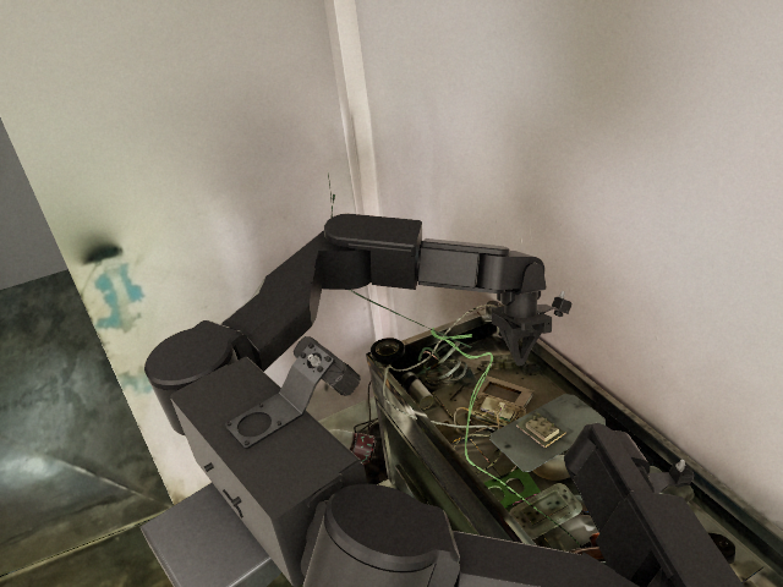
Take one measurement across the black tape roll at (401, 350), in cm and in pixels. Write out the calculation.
True size ~ 7.4 cm
Opposite edges: (371, 350), (404, 350)
Apparent size = 404 - 371 = 33 px
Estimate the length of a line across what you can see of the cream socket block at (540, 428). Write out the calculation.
True size ~ 6.8 cm
Opposite edges: (526, 418), (555, 440)
Apparent size = sqrt((555 - 526)**2 + (440 - 418)**2) = 36 px
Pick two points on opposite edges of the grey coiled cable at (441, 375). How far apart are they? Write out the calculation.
True size ~ 8.6 cm
Opposite edges: (430, 385), (459, 360)
Apparent size = sqrt((459 - 430)**2 + (385 - 360)**2) = 38 px
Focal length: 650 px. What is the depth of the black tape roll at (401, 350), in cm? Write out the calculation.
Distance = focal length * true size / apparent size = 650 * 7.4 / 33 = 145.8 cm
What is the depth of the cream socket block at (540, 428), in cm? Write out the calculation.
Distance = focal length * true size / apparent size = 650 * 6.8 / 36 = 122.8 cm
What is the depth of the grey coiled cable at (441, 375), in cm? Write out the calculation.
Distance = focal length * true size / apparent size = 650 * 8.6 / 38 = 147.1 cm
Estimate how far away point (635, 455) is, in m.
0.923
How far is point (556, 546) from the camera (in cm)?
106.7
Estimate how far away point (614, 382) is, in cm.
124.6
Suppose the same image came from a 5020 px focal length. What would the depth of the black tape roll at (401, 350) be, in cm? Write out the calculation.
Distance = focal length * true size / apparent size = 5020 * 7.4 / 33 = 1125.7 cm
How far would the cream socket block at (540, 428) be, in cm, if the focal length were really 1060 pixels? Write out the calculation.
Distance = focal length * true size / apparent size = 1060 * 6.8 / 36 = 200.2 cm
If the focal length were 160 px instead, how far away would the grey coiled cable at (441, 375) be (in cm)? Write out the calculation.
Distance = focal length * true size / apparent size = 160 * 8.6 / 38 = 36.2 cm
